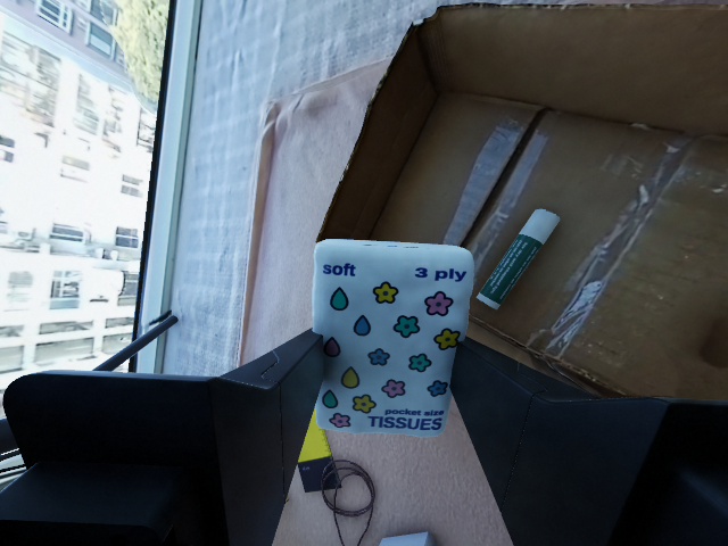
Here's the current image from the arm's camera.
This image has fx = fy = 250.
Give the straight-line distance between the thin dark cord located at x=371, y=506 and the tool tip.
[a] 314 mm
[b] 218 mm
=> b
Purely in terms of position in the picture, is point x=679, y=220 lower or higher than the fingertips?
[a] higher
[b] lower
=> a
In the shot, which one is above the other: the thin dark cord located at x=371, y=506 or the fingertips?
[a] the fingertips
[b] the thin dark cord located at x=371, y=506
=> a
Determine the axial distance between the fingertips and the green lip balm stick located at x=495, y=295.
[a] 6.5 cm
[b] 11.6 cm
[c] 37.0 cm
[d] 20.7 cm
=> a
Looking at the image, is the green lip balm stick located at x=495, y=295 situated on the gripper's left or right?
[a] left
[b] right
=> b
